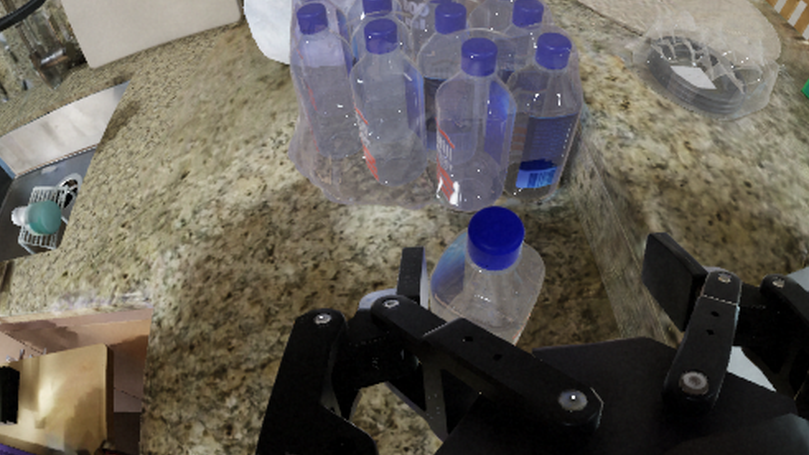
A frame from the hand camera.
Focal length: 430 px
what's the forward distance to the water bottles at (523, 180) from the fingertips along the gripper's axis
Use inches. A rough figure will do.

9 inches

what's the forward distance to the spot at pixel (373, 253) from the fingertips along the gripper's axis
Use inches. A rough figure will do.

9 inches

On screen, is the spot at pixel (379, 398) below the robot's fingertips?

yes

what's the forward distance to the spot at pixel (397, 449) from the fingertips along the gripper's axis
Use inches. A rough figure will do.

3 inches

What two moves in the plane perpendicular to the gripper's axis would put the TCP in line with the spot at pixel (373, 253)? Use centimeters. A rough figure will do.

left 10 centimeters and down 10 centimeters

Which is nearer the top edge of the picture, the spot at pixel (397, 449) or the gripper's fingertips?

the gripper's fingertips

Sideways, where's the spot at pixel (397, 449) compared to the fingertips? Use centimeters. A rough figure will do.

left 8 centimeters

